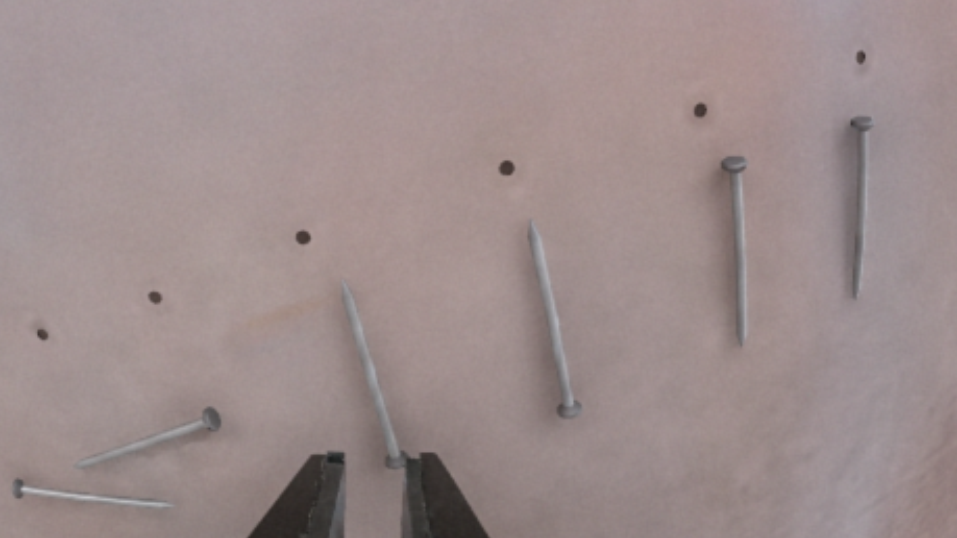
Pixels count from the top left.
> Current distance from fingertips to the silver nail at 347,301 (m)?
The gap between the jaw tips and the silver nail at 347,301 is about 0.029m.
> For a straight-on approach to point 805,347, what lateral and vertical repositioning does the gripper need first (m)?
Lining up the fingers on point 805,347 means moving them 0.087m right and 0.009m up.
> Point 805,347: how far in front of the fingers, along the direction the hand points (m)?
The forward distance from the fingertips along the tool axis to point 805,347 is 0.022m.
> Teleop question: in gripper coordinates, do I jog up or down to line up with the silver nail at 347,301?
For pointing at the silver nail at 347,301, the required vertical shift in the gripper's frame is up.
